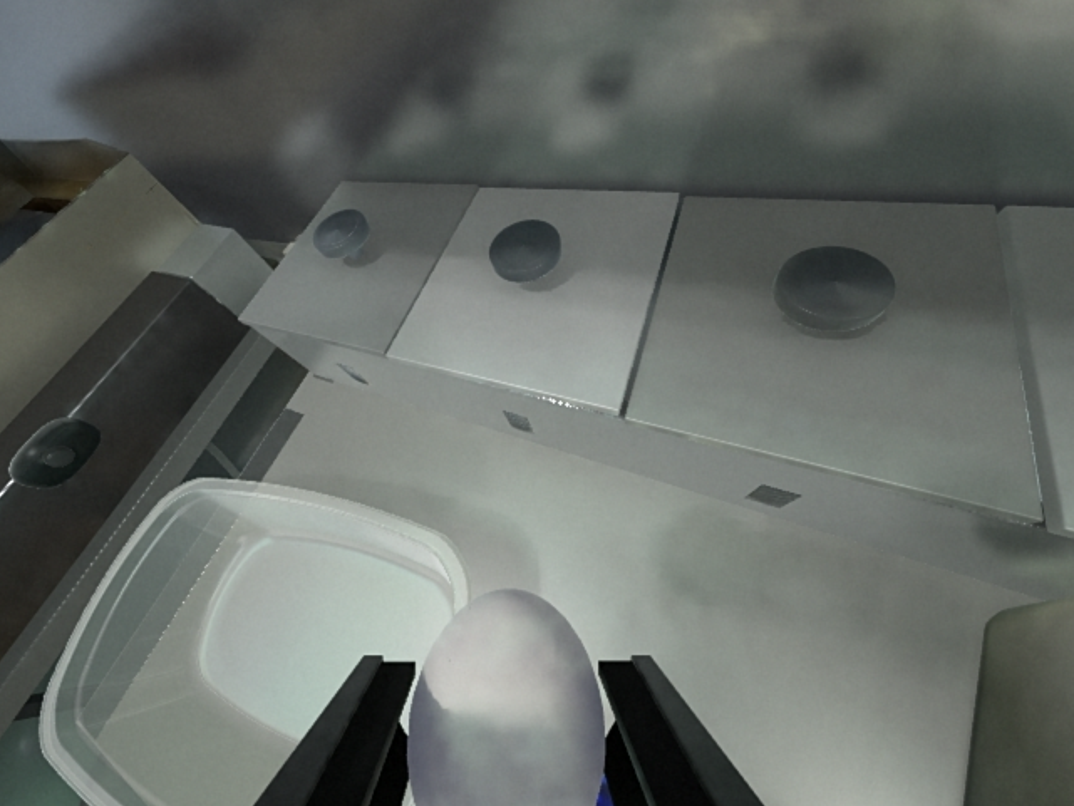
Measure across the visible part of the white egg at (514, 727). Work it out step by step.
Real span ≈ 3.8 cm
Opposite edges: (409, 727), (604, 727)
Span in the image = 604 - 409 = 195 px
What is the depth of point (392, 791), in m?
0.07
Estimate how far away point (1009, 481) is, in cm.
15.0
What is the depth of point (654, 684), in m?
0.07
